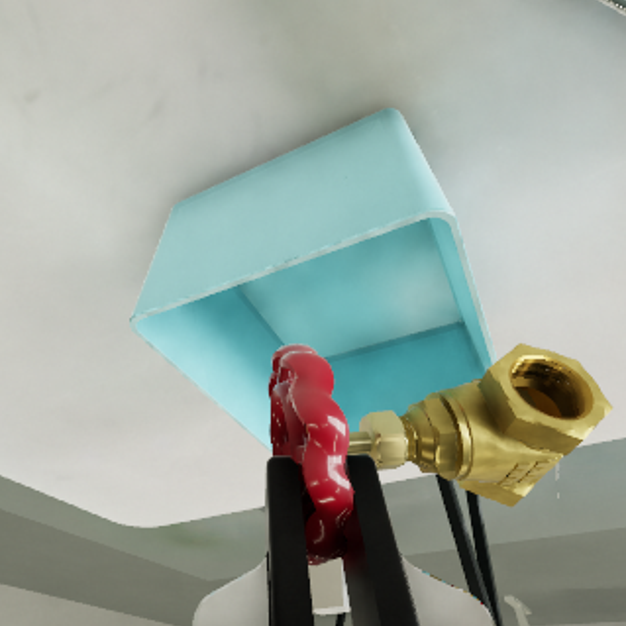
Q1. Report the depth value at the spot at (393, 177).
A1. 146 mm

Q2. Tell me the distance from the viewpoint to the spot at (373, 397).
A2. 263 mm

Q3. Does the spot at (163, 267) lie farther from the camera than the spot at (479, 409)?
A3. Yes

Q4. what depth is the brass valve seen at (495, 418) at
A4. 120 mm

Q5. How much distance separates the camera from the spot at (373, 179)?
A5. 149 mm

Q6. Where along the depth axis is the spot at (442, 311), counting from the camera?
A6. 261 mm

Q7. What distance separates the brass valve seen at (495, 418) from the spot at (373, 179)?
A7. 75 mm

